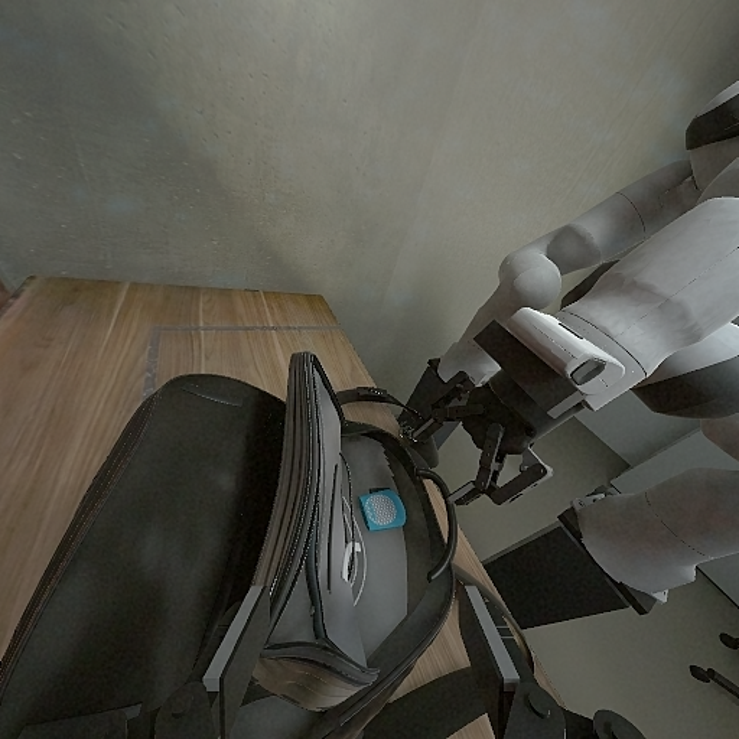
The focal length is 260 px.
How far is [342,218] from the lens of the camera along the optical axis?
2.811ft

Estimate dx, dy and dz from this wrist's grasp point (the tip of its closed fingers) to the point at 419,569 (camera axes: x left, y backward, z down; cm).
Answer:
(-6.9, -22.9, 16.1)

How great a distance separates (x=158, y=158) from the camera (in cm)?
60.4

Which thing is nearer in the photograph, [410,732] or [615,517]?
[410,732]

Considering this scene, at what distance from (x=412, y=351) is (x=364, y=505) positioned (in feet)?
3.805

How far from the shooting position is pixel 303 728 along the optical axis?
24.6 cm

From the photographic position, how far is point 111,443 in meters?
0.420

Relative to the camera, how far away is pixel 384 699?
242mm

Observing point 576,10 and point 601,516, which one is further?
point 576,10

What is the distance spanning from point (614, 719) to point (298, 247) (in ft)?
3.193

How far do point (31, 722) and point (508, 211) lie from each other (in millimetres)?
1516

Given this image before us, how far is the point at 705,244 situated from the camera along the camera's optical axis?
7.34 inches

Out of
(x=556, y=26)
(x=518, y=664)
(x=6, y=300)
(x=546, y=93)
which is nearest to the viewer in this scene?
(x=518, y=664)

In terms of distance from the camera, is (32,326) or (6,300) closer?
(32,326)

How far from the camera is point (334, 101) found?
2.180ft

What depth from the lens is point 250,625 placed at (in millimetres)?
101

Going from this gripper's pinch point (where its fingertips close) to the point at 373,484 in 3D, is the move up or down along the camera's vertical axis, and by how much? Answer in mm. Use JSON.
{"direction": "down", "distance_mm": 75}

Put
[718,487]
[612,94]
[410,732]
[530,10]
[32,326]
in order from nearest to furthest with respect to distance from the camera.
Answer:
[410,732] → [718,487] → [32,326] → [530,10] → [612,94]

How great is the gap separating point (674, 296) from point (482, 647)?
0.836 feet

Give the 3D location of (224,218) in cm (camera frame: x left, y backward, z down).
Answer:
(39.9, -72.9, -41.5)

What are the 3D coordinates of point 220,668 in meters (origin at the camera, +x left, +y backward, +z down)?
(0.048, -0.085, 0.096)

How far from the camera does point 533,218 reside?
1195 millimetres

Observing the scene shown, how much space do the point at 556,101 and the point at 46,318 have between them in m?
1.572

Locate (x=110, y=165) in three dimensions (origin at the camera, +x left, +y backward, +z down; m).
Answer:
(0.569, -0.582, -0.449)

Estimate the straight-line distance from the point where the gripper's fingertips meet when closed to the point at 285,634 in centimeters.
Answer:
7.0

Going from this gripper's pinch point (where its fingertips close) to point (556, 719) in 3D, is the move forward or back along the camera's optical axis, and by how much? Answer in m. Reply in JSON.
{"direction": "back", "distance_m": 0.054}

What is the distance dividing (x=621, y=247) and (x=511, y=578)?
784mm
